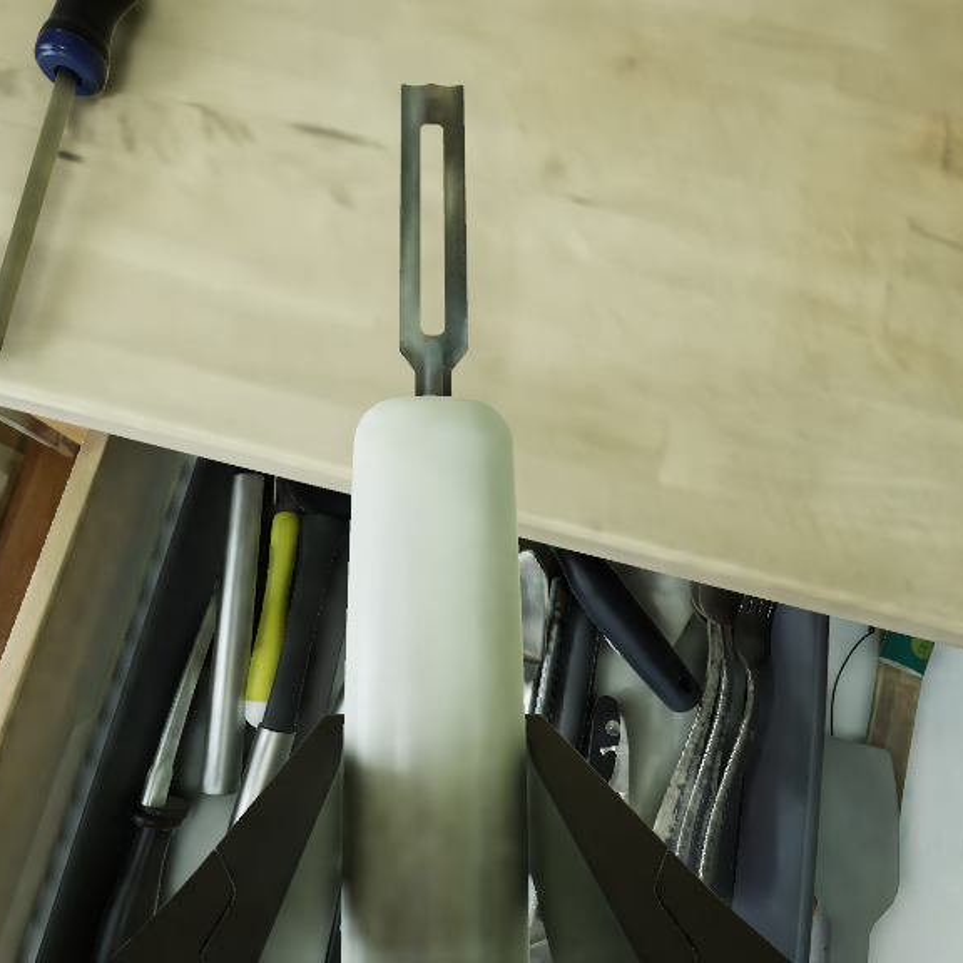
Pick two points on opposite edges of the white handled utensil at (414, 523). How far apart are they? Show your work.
Physical size ≈ 2.7 cm
Endpoints: (351, 523), (517, 523)
Size in the image = 517 - 351 = 166 px
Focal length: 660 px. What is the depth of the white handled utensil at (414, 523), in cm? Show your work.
Depth = focal length · physical size / size in the image = 660 · 2.7 / 166 = 10.7 cm
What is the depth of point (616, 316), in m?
0.217
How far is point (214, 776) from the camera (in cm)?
33.2
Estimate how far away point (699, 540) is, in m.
0.200
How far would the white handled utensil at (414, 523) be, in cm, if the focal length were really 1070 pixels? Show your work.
Depth = focal length · physical size / size in the image = 1070 · 2.7 / 166 = 17.4 cm
